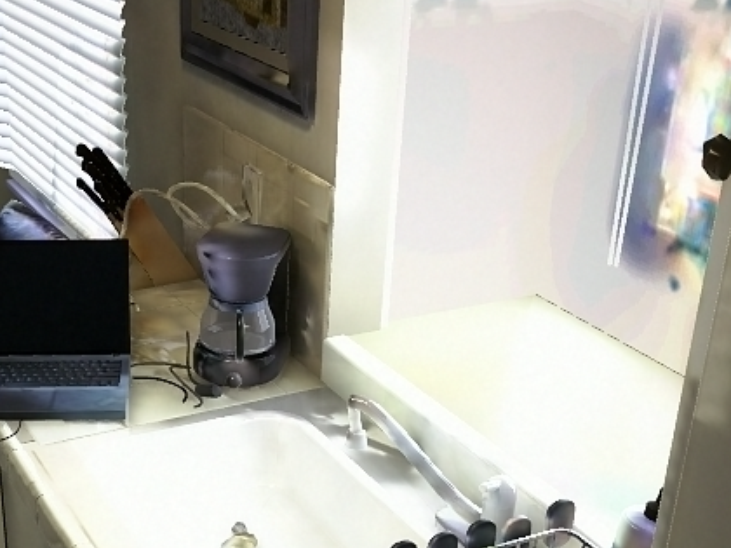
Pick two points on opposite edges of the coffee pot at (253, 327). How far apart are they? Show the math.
Actual size ≈ 13.3 cm
Edges: (200, 327), (274, 329)
Size in the image = sqrt((274 - 200)^2 + (329 - 327)^2) = 74 px
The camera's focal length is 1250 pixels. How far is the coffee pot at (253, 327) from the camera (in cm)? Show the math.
Distance from the camera = focal length * actual size / size in the image = 1250 * 13.3 / 74 = 224.7 cm
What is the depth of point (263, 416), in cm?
214.8
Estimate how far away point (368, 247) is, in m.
2.188
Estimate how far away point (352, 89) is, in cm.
204.2
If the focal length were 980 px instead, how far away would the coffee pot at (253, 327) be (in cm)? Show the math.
Distance from the camera = focal length * actual size / size in the image = 980 * 13.3 / 74 = 176.1 cm
